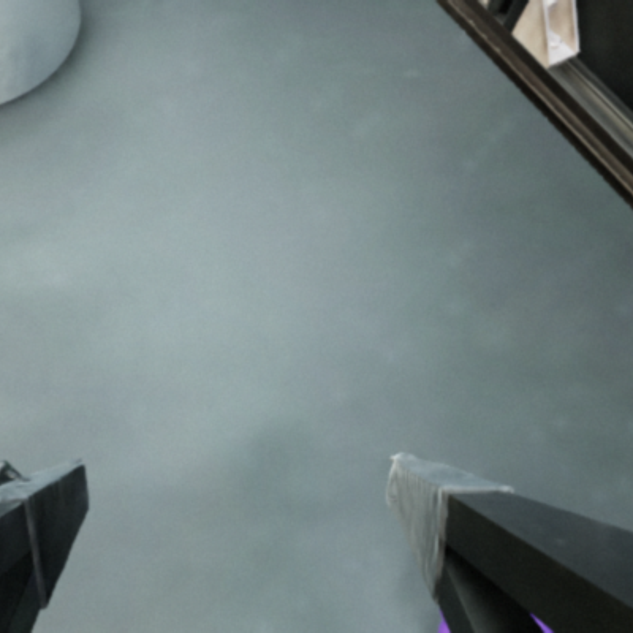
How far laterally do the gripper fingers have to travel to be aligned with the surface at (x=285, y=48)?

right by 1.1 in

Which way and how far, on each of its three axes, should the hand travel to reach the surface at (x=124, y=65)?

left by 2.3 in, up by 3.6 in, forward by 8.9 in

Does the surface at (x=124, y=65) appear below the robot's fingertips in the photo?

no

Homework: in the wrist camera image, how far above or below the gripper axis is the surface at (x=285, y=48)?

up by 3.9 in

